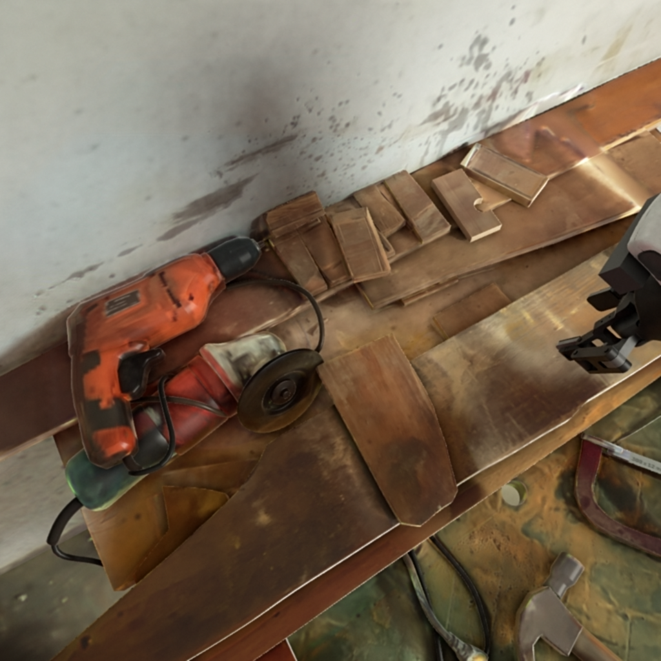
The orange drill near (106,365) — depth?
[1] 63.8 centimetres
[2] 35.8 centimetres
[1]
Range to point (498,112)?
[1] 47.2 centimetres
[2] 80.4 centimetres
[3] 27.7 centimetres
[2]
How far into the scene is the wood offcut near (513,172), counting from the camera?
[1] 79.5 centimetres
[2] 122.7 centimetres
[1]
